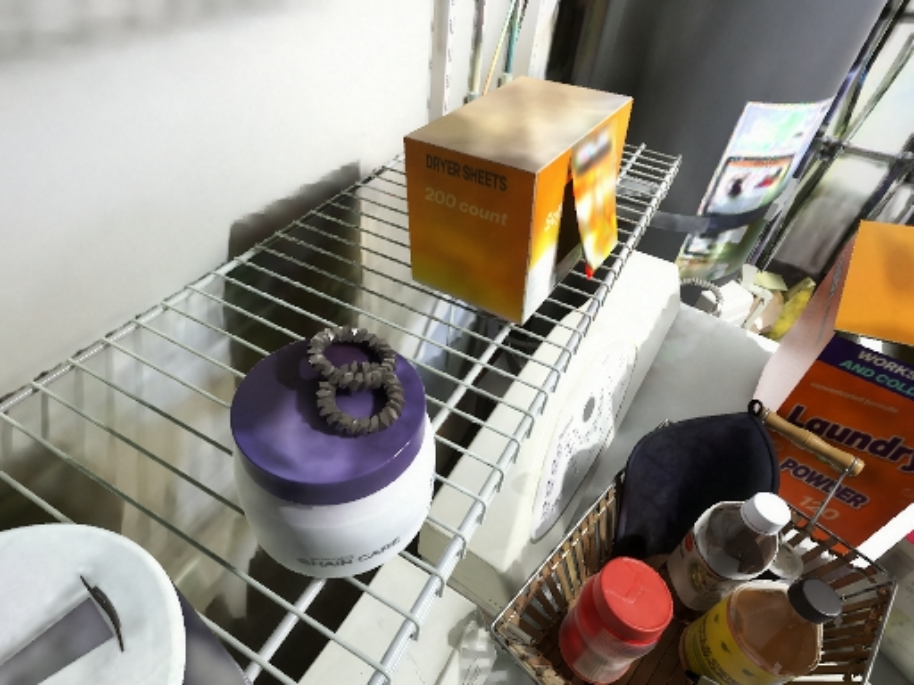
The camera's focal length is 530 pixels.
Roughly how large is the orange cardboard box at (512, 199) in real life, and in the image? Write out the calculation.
True size ≈ 17.2 cm
Edges: (407, 188), (615, 211)
Size in pixels = sqrt((615 - 407)^2 + (211 - 188)^2) = 209 px
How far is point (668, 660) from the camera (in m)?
0.524
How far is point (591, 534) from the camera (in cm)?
54.9
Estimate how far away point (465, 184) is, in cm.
36.8
